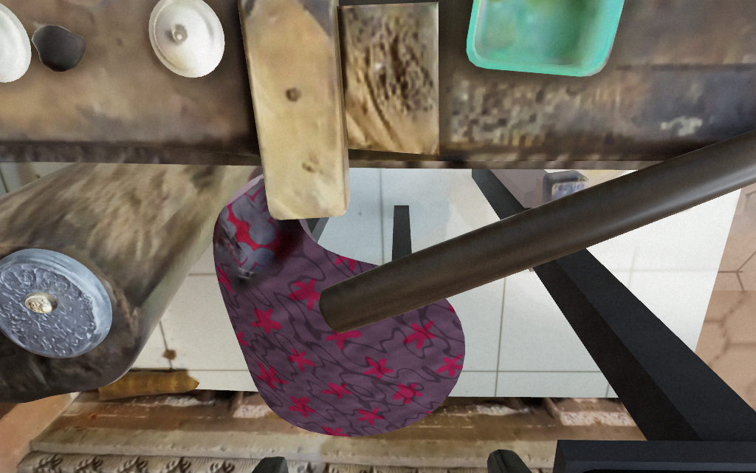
**Question:** I'm aiming for the round lid at (180, 26): left or right from here?
**Answer:** Left.

**Question:** Looking at this frame, how far are the fingertips from the wooden block at (307, 117)?
**Answer:** ~11cm.

**Question:** What horizontal-and-vertical displacement aligns the gripper with the spot at (260, 100)?
**Answer:** Left 4cm; up 7cm.

**Question:** Depth reading at the round lid at (180, 26)?
**Answer:** ~15cm.

